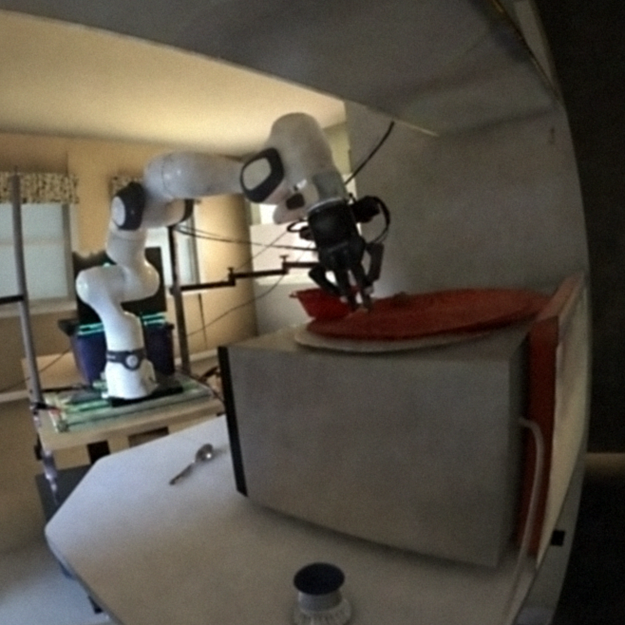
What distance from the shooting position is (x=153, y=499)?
0.77m

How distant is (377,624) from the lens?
0.45 meters

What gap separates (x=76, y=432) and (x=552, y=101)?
1.39m

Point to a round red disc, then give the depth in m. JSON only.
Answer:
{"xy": [480, 304], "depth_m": 0.731}

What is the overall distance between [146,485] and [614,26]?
8.009 ft

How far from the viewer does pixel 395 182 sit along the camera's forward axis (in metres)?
1.10

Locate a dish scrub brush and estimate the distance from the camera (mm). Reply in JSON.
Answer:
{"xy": [327, 613], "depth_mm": 445}

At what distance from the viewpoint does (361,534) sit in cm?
59.8

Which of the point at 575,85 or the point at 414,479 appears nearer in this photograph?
the point at 414,479

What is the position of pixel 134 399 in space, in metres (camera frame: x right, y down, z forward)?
(-0.505, 0.269, 1.211)

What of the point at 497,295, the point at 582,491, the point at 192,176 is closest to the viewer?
the point at 497,295

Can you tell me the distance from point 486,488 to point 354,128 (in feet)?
3.20

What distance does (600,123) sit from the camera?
1.60 m

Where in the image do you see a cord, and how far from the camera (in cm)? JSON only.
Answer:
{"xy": [532, 510], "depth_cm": 42.0}

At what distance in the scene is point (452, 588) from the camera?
48.9cm

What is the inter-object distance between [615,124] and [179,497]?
83.78 inches

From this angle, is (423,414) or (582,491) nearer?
(423,414)

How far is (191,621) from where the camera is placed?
46.0cm

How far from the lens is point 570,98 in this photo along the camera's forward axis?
1.66 m

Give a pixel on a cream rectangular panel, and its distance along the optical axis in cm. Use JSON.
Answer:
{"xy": [568, 365], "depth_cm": 51.1}

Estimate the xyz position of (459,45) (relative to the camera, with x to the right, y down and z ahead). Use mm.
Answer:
(197, -329, 472)
